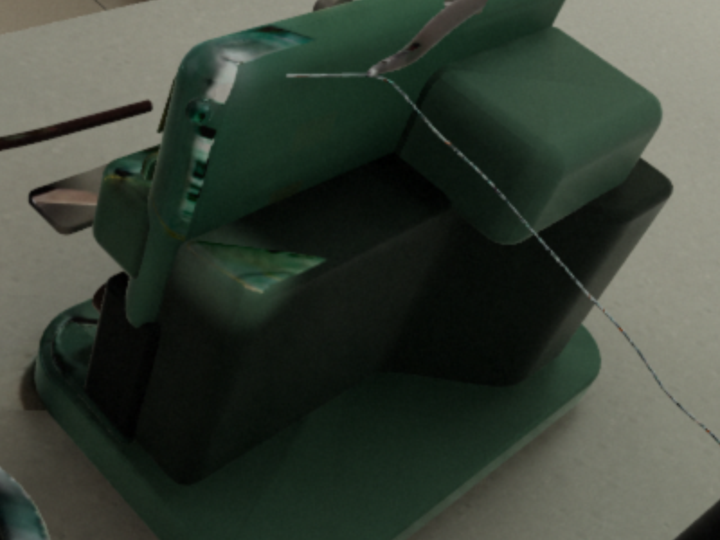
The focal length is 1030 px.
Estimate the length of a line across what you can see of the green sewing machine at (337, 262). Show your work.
Actual size ≈ 26.1 cm
Edges: (90, 459), (599, 56)
Size in the image = √((599 − 90)² + (459 − 56)²) = 649 px
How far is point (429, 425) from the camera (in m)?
0.468
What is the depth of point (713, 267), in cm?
65.3
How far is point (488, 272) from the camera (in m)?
0.437
